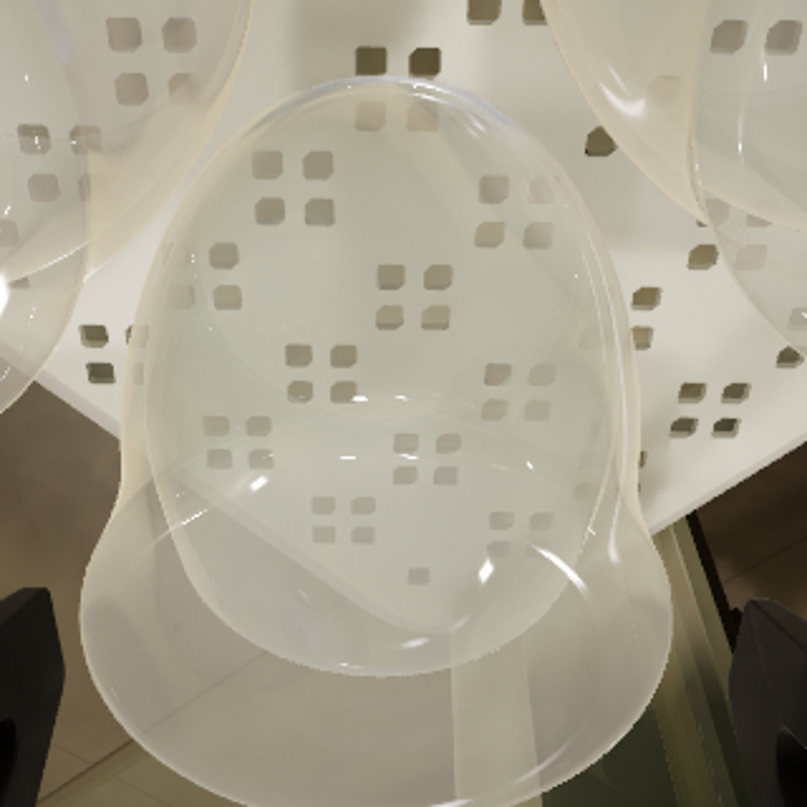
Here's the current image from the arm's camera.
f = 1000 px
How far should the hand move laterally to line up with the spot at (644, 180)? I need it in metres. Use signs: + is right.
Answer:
+0.039
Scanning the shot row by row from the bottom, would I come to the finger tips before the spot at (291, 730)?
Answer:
no
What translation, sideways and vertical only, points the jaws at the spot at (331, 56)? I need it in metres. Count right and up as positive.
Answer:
-0.010, +0.054
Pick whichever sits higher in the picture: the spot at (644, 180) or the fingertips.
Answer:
the spot at (644, 180)
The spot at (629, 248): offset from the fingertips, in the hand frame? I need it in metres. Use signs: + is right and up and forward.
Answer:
+0.038, +0.023, +0.069
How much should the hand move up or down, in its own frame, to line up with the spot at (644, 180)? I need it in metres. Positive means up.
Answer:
+0.035
